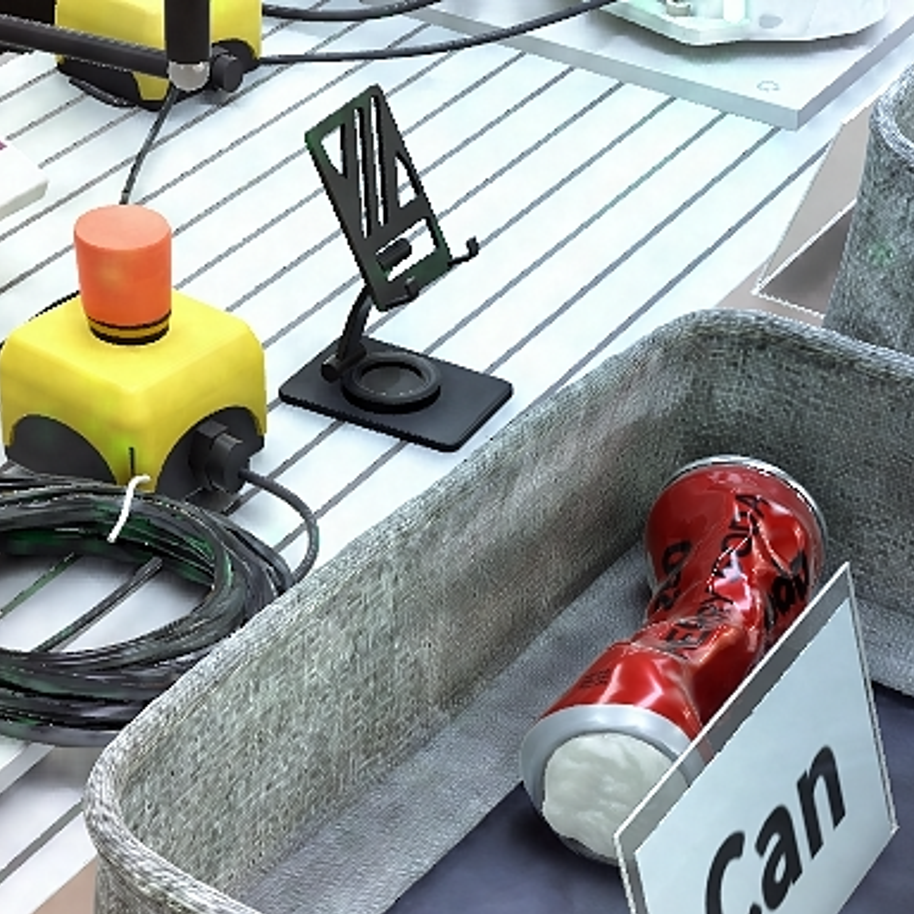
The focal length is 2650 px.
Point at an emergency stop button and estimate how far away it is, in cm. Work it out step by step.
Location: (115, 393)
Edges: (16, 326), (266, 372)
Size in pixels = √((266 − 16)² + (372 − 326)²) = 254 px
Real size ≈ 9.8 cm
Distance from the camera = focal length × real size / size in pixels = 2650 × 9.8 / 254 = 102.2 cm
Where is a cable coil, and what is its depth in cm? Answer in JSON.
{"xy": [124, 520], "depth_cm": 97.3}
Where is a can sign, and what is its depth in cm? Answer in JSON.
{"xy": [758, 767], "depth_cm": 62.3}
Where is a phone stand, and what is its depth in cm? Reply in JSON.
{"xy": [382, 401], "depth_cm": 110.1}
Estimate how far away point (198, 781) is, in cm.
60.7
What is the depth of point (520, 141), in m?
1.33
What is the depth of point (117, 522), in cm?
97.1
